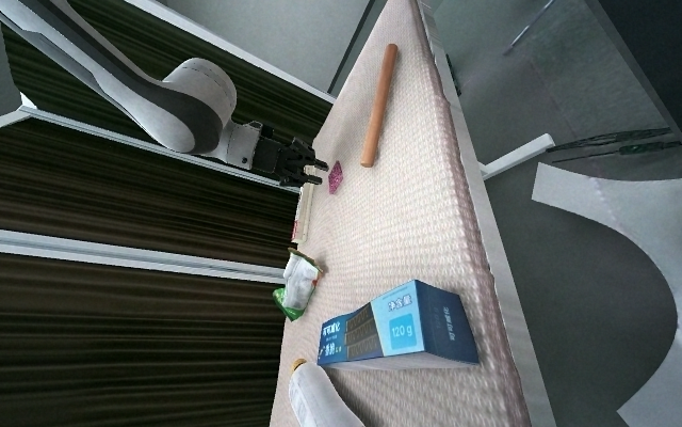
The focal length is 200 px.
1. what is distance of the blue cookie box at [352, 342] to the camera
21.5cm
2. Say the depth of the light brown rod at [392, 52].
37.8cm
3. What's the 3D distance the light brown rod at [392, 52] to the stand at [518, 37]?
98.1cm
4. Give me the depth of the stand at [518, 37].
89.5cm
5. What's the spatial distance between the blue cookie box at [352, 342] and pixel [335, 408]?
9.4cm
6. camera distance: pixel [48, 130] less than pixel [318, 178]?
no
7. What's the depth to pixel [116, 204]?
67.1cm
